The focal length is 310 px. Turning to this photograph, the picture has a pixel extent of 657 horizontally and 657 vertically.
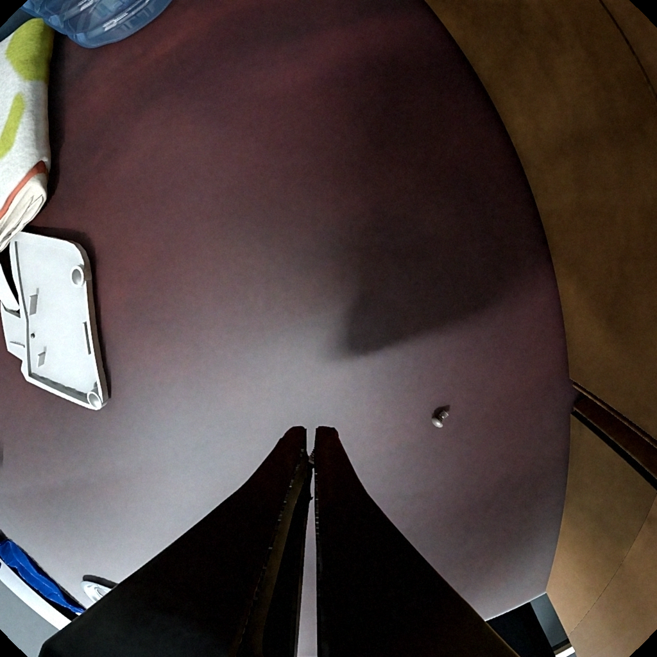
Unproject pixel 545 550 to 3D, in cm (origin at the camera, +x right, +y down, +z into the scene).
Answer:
(16.2, 16.5, 14.5)

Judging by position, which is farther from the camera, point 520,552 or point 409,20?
point 520,552

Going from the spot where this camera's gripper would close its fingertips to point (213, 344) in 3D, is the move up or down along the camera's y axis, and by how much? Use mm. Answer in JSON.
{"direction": "up", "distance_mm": 26}

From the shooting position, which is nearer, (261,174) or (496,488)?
(261,174)

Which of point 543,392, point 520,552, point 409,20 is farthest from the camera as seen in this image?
point 520,552

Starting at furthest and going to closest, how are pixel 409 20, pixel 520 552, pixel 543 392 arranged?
pixel 520 552
pixel 543 392
pixel 409 20

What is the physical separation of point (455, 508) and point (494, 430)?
48 mm

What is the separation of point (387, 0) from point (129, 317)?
16.1cm

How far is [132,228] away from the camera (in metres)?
0.093

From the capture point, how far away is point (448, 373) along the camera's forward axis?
106 mm

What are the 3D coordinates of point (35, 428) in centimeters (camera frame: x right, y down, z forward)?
(-18.1, 6.2, 12.1)

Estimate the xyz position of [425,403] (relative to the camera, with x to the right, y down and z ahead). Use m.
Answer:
(0.037, 0.028, 0.110)

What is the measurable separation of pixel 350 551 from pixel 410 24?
0.491ft

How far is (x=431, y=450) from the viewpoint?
4.55 inches

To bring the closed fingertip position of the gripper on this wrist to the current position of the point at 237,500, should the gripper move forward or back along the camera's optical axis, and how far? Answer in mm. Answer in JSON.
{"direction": "back", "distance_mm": 39}

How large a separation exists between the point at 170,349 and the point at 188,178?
2.45 inches

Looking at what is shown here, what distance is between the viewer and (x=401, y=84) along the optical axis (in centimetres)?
7.9

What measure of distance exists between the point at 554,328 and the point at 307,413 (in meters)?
0.105

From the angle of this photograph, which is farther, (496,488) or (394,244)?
(496,488)

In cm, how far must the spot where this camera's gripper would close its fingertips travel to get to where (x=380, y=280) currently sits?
5.5

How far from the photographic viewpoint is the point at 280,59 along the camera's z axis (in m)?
0.077

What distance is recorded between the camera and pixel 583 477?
0.345ft

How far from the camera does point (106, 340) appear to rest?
104 mm

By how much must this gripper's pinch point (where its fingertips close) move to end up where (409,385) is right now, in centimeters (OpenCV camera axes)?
(3.4, -1.1, 2.7)

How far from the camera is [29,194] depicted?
0.254 ft

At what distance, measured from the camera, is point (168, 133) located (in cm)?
8.4

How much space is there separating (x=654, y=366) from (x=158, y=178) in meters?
0.173
